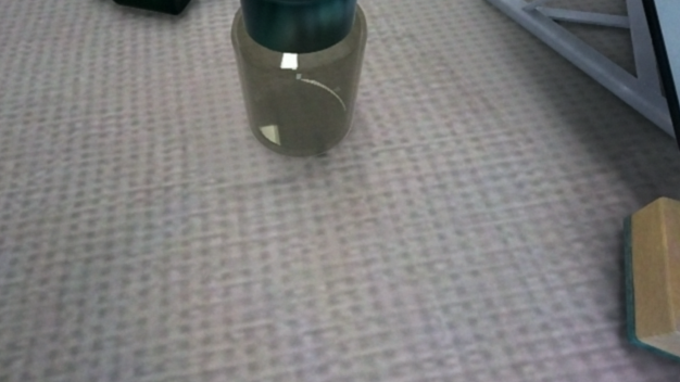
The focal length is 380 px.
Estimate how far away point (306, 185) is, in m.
0.246
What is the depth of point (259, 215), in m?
0.236
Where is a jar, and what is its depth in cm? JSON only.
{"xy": [303, 97], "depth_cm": 20.4}
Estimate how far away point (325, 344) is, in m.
0.196
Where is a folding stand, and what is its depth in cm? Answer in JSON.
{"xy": [645, 94], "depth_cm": 26.2}
